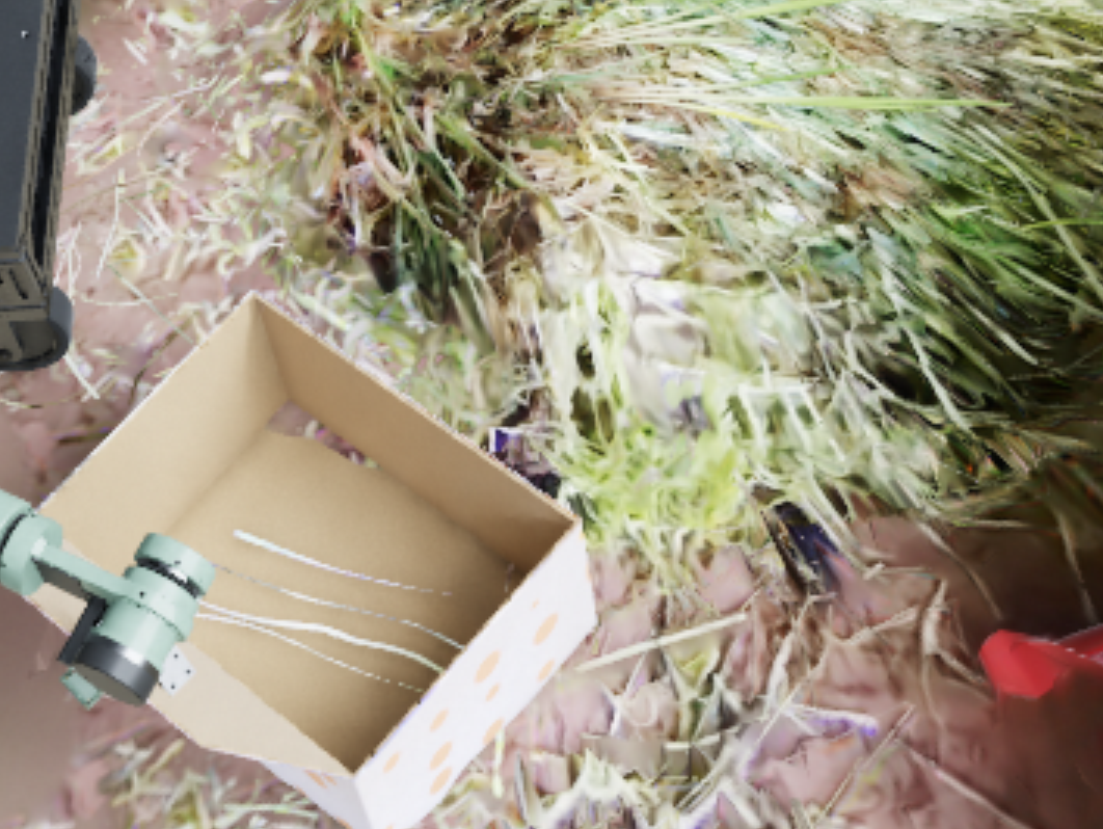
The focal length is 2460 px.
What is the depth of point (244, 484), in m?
2.626
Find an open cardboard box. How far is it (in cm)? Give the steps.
Position in the image: (403, 740)
Edge pixels: (131, 411), (501, 729)
Apparent span = sqrt((501 - 131)^2 + (729 - 411)^2) = 488 px
True span: about 47.5 cm
Depth = focal length * true span / apparent span = 2460 * 47.5 / 488 = 239.4 cm
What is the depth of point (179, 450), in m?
2.545
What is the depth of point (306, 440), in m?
2.643
